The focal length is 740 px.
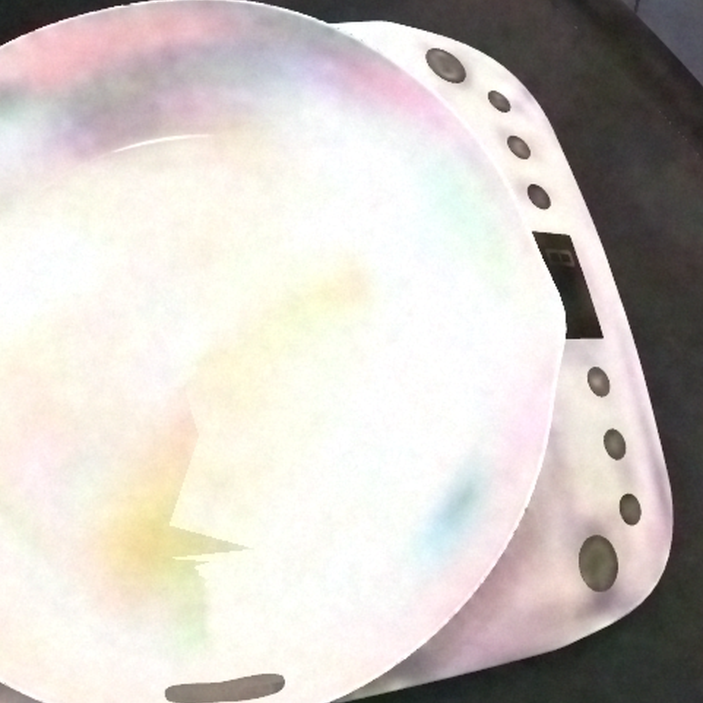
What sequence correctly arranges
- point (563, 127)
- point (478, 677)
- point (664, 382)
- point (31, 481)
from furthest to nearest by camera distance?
point (563, 127)
point (664, 382)
point (478, 677)
point (31, 481)

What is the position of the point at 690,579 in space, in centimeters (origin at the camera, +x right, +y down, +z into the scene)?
(9.3, 5.7, 17.9)

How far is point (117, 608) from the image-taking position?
121mm

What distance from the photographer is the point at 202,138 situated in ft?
0.449

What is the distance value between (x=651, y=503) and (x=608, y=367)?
0.032m

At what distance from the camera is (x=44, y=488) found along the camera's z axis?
4.88 inches

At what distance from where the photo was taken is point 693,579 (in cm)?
17.9

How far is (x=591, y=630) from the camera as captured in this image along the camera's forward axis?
139mm

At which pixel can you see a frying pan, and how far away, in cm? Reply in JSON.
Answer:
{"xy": [62, 306], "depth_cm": 12.9}

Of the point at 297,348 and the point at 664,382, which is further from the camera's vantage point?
the point at 664,382

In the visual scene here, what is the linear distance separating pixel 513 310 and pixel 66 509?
86 mm

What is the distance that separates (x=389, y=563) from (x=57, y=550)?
0.060 m

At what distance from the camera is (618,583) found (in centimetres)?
14.6

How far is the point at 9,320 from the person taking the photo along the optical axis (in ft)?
0.417

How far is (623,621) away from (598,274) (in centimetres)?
8.6

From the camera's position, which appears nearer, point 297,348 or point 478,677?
point 297,348

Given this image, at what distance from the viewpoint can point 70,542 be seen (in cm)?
12.3

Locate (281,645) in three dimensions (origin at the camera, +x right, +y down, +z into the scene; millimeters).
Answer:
(-11, 50, 119)
